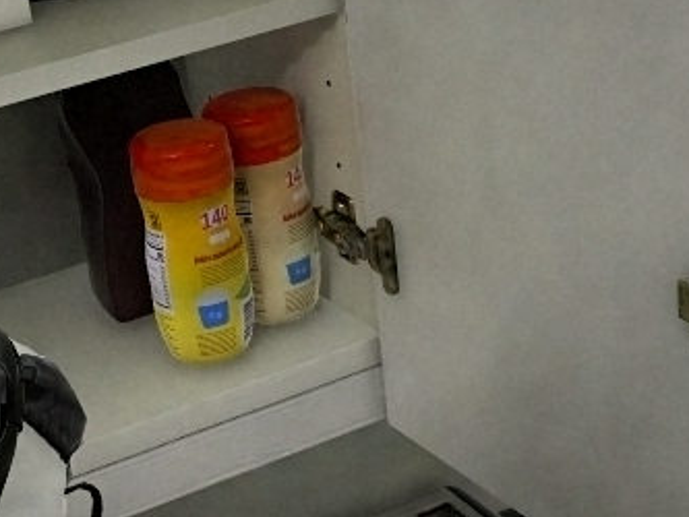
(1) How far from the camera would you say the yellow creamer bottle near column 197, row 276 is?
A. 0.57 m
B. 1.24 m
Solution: B. 1.24 m
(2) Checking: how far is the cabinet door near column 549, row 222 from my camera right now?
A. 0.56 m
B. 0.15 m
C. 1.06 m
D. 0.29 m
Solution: C. 1.06 m
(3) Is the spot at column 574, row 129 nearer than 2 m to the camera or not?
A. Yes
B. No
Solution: A. Yes
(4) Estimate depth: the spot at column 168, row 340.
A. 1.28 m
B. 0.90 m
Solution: A. 1.28 m
